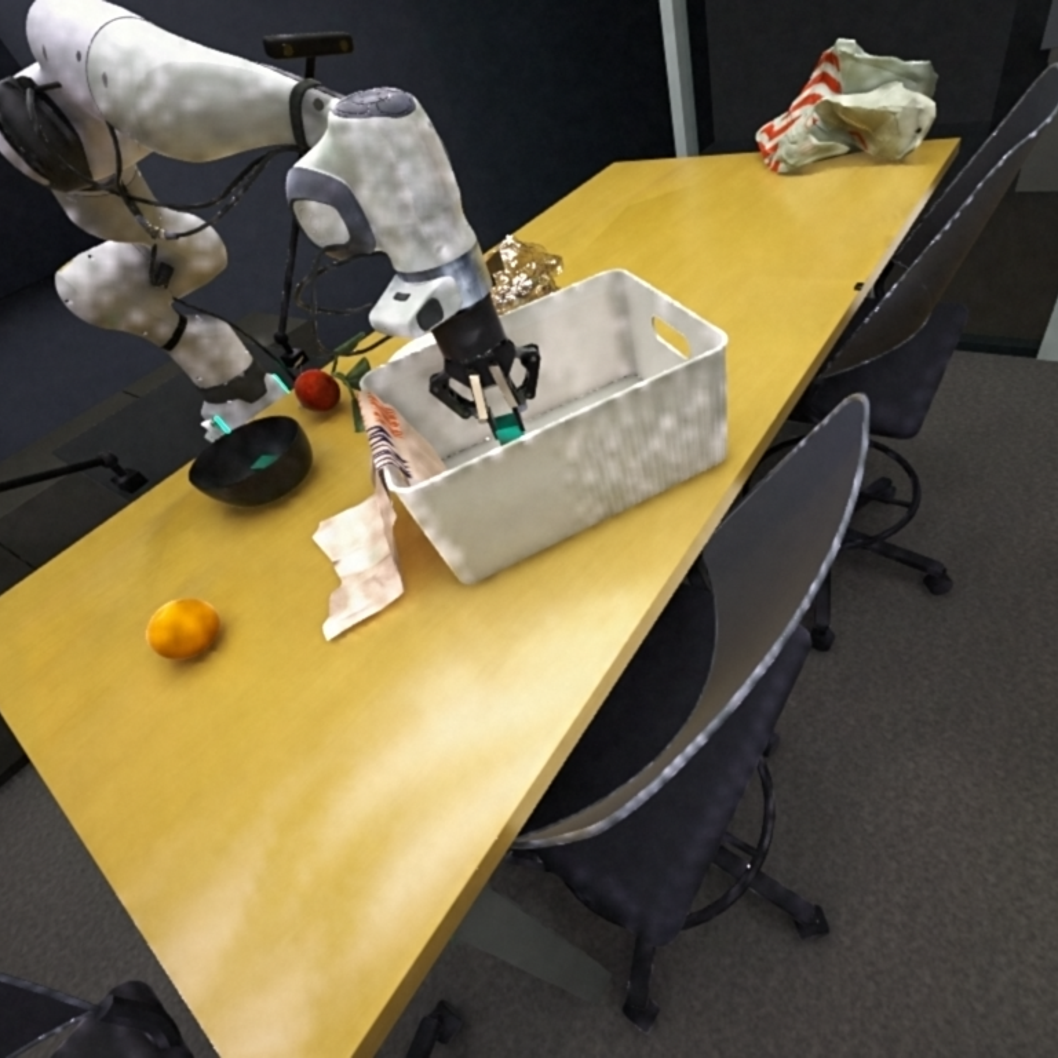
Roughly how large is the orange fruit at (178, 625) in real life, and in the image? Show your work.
Real size ≈ 6.8 cm
Edges: (161, 607), (203, 650)
Apparent size = √((203 - 161)² + (650 - 607)²) = 60 px
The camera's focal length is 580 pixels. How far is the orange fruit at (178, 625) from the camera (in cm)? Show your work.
Distance = focal length × real size / apparent size = 580 × 6.8 / 60 = 65.7 cm
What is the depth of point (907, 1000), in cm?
108.7
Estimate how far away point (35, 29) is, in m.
0.57
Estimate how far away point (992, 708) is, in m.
1.40
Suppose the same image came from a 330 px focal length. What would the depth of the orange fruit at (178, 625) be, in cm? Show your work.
Distance = focal length × real size / apparent size = 330 × 6.8 / 60 = 37.4 cm
